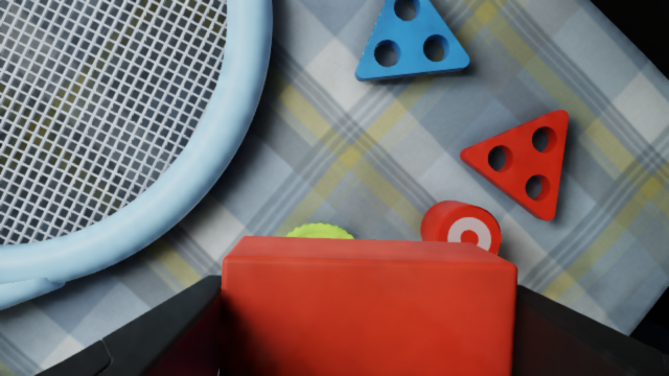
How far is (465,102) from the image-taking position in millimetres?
231

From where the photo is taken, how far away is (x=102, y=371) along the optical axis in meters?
0.06

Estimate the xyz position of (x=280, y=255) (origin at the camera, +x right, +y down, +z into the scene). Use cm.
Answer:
(-1.1, 1.3, 9.9)

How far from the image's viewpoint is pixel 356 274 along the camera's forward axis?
98 mm

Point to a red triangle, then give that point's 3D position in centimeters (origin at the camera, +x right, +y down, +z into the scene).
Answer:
(521,135), at (8.4, -2.4, 22.3)

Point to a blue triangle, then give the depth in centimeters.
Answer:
(409, 44), 21.8 centimeters

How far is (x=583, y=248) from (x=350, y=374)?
7.13 inches

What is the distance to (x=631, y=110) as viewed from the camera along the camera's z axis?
0.772 ft

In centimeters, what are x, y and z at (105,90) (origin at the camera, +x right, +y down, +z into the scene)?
(-9.7, -4.1, 21.1)

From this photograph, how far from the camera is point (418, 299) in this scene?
98 mm

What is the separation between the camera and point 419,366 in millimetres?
99

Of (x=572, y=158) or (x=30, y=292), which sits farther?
(x=572, y=158)

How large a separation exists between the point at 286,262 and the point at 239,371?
0.02 m

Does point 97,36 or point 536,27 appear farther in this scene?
point 536,27

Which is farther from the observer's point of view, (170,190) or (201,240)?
(201,240)

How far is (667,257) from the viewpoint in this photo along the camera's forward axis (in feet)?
0.79

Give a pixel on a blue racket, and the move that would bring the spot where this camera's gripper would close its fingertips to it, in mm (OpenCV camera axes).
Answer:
(54, 268), offset (-120, 8, 95)

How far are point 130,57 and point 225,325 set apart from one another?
16.5 centimetres

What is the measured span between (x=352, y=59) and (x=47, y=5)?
0.13 meters

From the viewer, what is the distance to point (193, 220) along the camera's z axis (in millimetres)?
227
